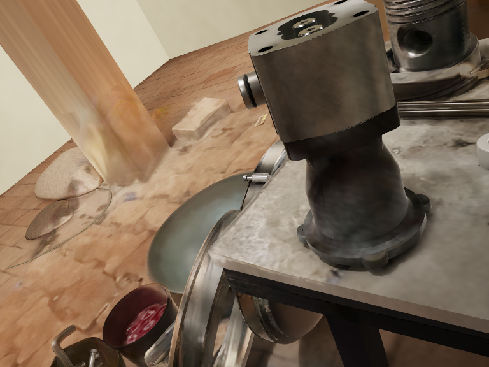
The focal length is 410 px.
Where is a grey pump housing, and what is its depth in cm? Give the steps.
Position in the image: (298, 80)
Endpoints: (242, 97), (385, 49)
Apparent size = √((385 - 242)² + (97 - 49)²) = 151 px
True size ≈ 11.0 cm
Depth = focal length × true size / apparent size = 410 × 11.0 / 151 = 29.9 cm
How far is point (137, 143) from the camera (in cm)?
164.4
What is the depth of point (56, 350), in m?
0.776
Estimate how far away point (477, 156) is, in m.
0.403
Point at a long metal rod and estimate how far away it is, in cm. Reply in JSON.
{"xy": [468, 111], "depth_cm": 47.6}
